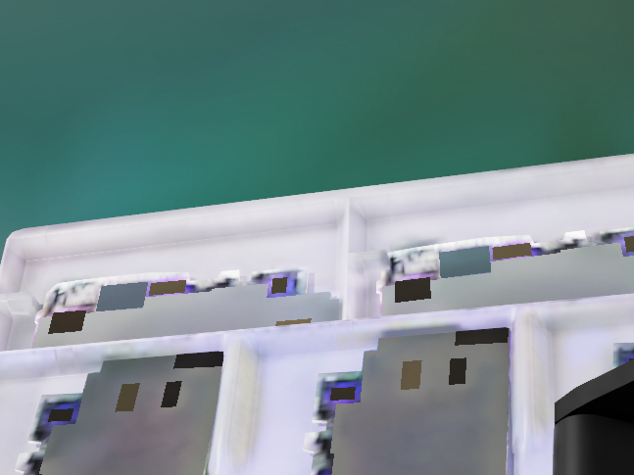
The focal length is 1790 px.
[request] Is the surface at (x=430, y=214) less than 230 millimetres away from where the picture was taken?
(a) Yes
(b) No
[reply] b
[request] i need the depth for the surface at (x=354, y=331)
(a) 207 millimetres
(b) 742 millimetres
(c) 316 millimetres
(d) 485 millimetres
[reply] d
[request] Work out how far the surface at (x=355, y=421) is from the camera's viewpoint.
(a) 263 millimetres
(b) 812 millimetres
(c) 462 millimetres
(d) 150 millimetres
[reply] c
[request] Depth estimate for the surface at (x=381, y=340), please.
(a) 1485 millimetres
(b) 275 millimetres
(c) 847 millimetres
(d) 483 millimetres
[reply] d
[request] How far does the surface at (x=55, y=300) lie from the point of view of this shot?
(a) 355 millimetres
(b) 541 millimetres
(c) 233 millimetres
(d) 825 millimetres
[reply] b
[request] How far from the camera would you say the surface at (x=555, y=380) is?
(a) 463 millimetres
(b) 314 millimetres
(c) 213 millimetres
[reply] a
